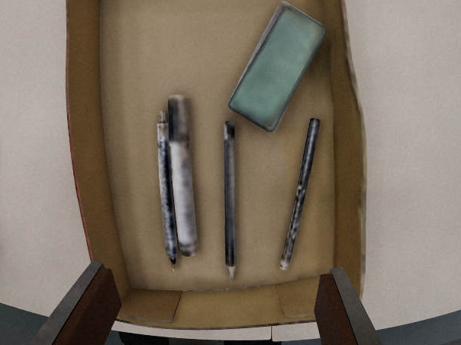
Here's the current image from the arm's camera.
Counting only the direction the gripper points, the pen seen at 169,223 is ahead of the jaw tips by eighteen centimetres.
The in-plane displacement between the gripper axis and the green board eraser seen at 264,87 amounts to two centimetres right and four centimetres up.
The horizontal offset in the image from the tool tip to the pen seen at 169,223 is six centimetres left.
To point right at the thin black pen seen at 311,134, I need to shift seven centimetres right and zero centimetres up.
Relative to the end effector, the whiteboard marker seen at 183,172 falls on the left.
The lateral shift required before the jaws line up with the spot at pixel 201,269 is four centimetres left.
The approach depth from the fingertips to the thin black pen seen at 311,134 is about nineteen centimetres.
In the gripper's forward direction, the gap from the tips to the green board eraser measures eighteen centimetres.
